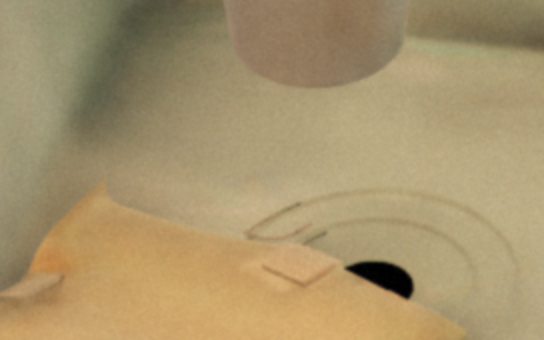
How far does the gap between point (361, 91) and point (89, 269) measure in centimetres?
9.8

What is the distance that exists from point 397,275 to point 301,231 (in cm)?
3.2

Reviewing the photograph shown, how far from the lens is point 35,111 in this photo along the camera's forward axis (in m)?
0.693

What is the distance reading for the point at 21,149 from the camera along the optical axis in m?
0.686

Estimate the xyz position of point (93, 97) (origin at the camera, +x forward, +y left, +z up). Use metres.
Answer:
(0.724, 0.041, 0.017)

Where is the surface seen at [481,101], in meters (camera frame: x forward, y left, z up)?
(0.718, -0.048, 0.016)

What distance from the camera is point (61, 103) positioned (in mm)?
708

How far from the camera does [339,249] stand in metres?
0.684

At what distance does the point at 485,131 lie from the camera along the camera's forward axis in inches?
27.93

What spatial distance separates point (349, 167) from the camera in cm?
70.2

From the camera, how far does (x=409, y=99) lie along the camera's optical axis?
0.720 meters

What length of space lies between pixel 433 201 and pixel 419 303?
0.032 m

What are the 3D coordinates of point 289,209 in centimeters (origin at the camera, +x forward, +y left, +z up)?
(69.2, -0.4, -0.9)

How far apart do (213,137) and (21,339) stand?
95mm

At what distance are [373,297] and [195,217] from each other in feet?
0.210

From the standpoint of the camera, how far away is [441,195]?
0.693 meters

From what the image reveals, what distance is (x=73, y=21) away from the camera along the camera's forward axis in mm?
713

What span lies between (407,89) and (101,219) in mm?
93
